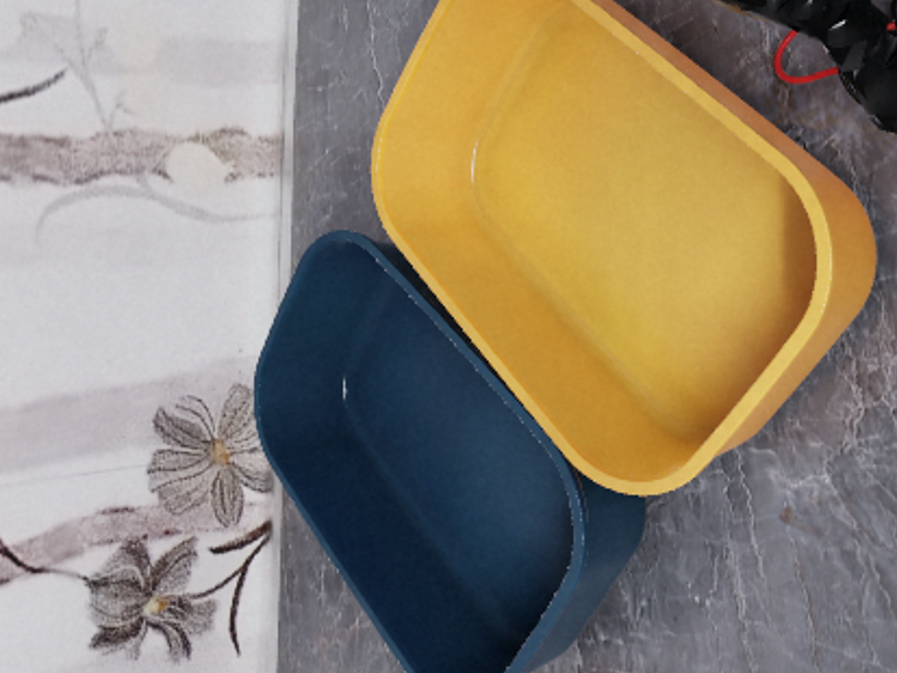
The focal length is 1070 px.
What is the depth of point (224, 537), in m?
0.77
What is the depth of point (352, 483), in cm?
64.0
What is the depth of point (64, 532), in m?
0.70
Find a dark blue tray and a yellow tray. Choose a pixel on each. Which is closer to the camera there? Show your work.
Dark blue tray: at (378, 367), depth ≈ 66.3 cm
Yellow tray: at (520, 92), depth ≈ 57.7 cm
Compare the depths: 57.7 < 66.3
Closer: yellow tray
